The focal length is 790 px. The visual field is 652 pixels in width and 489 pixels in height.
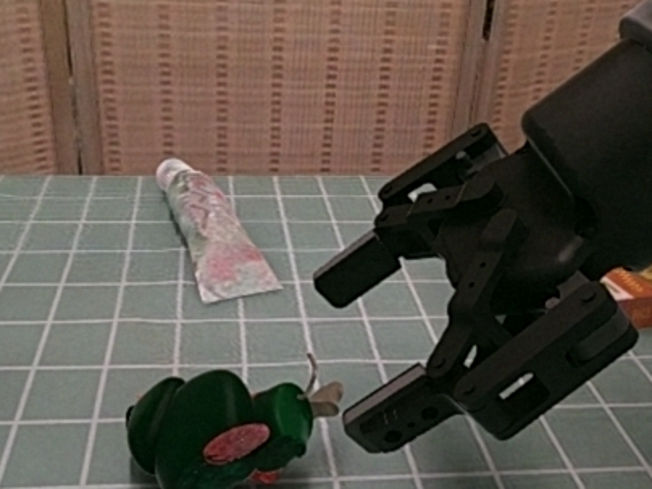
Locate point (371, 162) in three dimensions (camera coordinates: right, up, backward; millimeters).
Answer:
(60, 107, -1044)

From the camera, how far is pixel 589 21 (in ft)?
3.573

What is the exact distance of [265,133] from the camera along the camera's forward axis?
98.6 cm

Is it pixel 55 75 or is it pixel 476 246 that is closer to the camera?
pixel 476 246

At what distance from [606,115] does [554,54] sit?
868 millimetres

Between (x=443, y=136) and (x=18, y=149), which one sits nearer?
(x=18, y=149)

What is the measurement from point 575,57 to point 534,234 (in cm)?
89.4

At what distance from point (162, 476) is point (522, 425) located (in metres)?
0.154

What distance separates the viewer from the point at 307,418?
1.109 feet

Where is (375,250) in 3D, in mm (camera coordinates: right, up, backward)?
(22, -3, -356)

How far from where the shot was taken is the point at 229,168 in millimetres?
991

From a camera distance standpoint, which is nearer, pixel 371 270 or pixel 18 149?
pixel 371 270

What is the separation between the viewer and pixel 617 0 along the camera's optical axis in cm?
109.7

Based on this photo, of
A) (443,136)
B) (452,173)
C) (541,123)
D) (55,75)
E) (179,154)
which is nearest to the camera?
(541,123)

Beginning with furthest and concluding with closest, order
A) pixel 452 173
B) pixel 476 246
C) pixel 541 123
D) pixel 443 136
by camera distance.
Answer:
pixel 443 136
pixel 452 173
pixel 476 246
pixel 541 123

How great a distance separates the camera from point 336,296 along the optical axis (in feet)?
1.204

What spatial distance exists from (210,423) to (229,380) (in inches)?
0.89

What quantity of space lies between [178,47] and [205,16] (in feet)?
0.152

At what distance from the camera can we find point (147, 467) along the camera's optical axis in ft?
1.104

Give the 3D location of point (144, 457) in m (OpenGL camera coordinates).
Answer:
(-0.079, -0.092, -0.336)

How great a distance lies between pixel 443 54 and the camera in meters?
1.010

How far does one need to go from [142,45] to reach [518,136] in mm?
524

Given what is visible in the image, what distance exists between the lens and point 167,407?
34.8 cm
